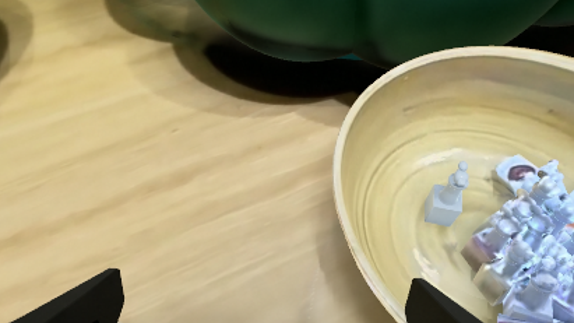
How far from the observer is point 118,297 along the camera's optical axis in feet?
0.36

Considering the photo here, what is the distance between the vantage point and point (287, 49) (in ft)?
1.24

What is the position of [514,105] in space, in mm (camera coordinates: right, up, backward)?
(223, 56, -352)

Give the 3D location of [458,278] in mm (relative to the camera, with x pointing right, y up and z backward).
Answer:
(150, -101, -314)

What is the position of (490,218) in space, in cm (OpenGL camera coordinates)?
(17.5, -4.8, -30.8)

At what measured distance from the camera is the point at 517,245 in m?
0.26

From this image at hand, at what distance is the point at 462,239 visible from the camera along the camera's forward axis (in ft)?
1.09

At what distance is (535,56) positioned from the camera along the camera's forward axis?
12.59 inches

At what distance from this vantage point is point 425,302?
0.10 m

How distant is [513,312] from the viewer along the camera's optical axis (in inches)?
10.25

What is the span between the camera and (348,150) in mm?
294

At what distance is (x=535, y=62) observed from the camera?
0.32 meters

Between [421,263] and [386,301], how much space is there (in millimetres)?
124
